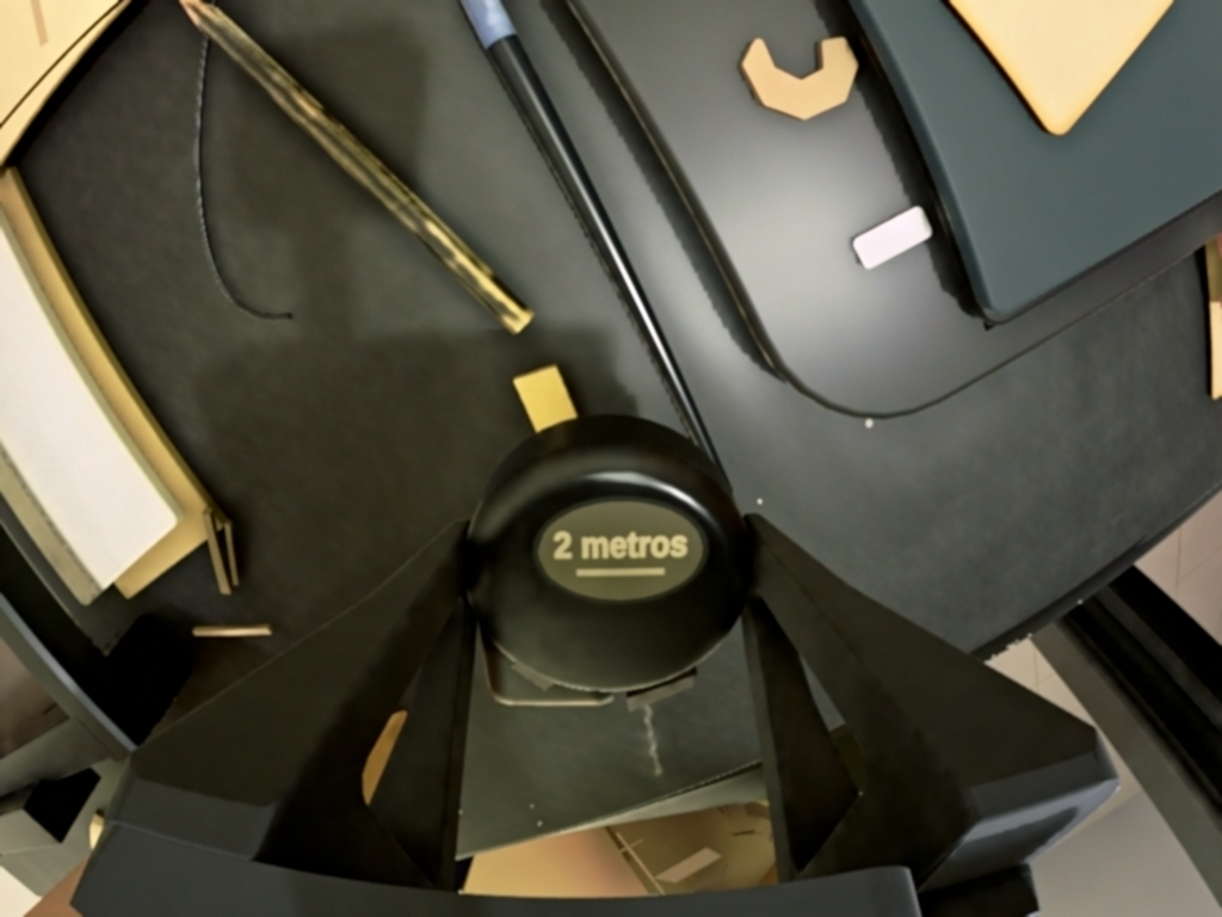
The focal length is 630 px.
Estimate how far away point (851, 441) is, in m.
0.17
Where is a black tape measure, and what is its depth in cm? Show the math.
Pixel: (624, 594)
Opposite edges: (464, 553), (751, 570)
Size in the image = sqrt((751 - 464)^2 + (570 - 553)^2) = 288 px
True size ≈ 4.7 cm
Depth = focal length * true size / size in the image = 630 * 4.7 / 288 = 10.3 cm
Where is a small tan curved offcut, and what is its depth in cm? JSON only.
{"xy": [788, 99], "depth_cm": 11.2}
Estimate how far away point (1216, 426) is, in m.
0.17
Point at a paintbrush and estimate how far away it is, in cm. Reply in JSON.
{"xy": [548, 135], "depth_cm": 12.7}
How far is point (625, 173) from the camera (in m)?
0.14
